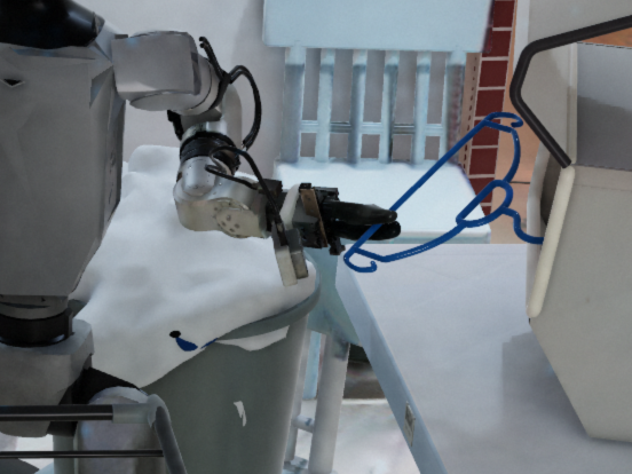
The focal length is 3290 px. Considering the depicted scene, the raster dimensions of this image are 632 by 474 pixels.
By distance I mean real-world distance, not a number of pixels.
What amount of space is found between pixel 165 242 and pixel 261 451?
0.307m

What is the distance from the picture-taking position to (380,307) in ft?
11.967

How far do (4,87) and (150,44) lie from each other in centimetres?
15.8

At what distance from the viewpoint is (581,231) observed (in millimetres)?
3297

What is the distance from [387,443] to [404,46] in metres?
0.638

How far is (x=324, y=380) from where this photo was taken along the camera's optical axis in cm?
418.7

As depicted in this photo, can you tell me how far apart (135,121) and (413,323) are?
64.10 inches

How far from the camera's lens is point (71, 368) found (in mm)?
3547

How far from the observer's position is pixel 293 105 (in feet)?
16.908

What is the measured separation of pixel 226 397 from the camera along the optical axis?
12.968 ft

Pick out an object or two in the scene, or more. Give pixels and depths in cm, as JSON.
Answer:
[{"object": "blue hanger", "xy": [516, 219], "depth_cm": 338.6}, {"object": "black drying rack", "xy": [112, 411], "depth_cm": 313.4}]

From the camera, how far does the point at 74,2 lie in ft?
11.356

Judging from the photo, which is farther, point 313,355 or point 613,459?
point 313,355

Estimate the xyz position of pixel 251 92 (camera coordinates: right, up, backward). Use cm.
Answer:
(-10.2, 22.9, -519.8)

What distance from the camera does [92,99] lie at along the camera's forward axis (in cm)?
339.9

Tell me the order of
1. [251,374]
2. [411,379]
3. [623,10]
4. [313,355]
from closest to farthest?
1. [623,10]
2. [411,379]
3. [251,374]
4. [313,355]

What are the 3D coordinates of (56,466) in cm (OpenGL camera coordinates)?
(-32.3, -28.6, -409.9)

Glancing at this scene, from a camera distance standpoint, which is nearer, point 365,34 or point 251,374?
point 251,374
